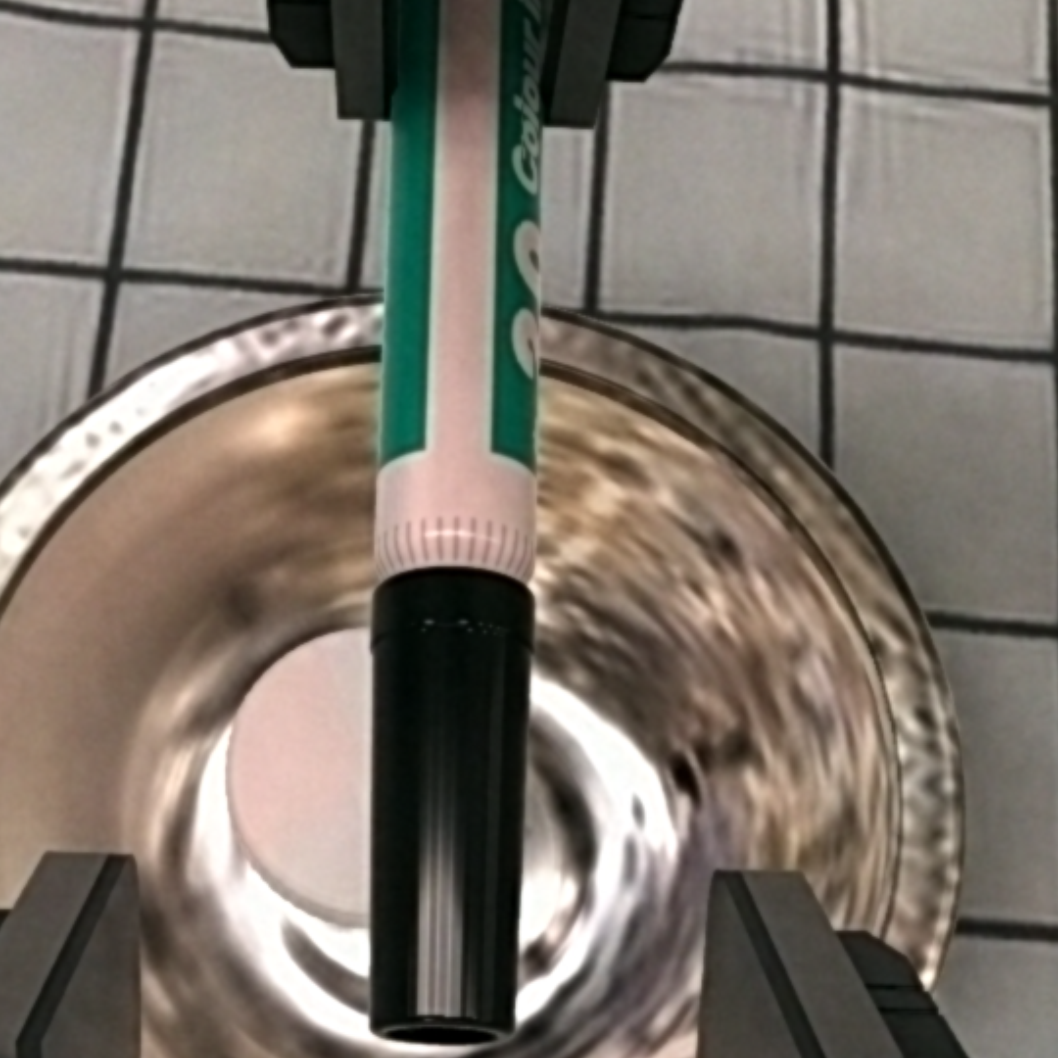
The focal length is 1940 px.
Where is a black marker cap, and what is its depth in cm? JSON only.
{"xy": [435, 808], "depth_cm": 17.8}
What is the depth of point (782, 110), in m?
0.32
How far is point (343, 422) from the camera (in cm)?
26.8
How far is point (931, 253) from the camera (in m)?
0.32
